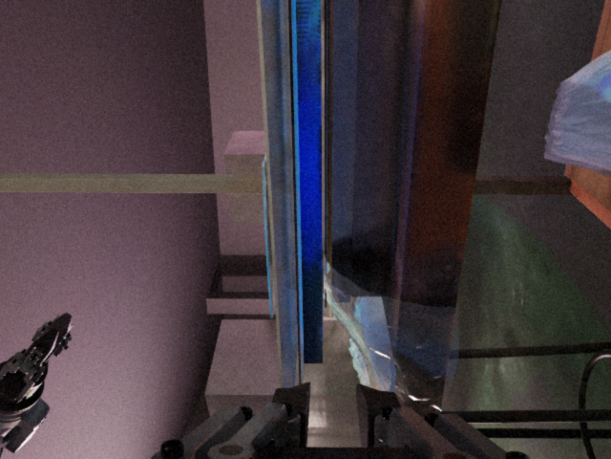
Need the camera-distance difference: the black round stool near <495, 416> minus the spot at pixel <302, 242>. 65 cm
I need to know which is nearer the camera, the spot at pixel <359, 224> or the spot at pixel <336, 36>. the spot at pixel <336, 36>
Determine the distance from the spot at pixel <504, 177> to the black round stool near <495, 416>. 70 cm
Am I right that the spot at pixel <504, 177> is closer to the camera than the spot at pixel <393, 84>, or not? no
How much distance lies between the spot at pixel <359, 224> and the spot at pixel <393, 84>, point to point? 11 cm
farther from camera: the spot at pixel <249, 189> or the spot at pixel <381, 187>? the spot at pixel <249, 189>
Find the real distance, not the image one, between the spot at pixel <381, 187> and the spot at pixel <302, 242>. 14 cm
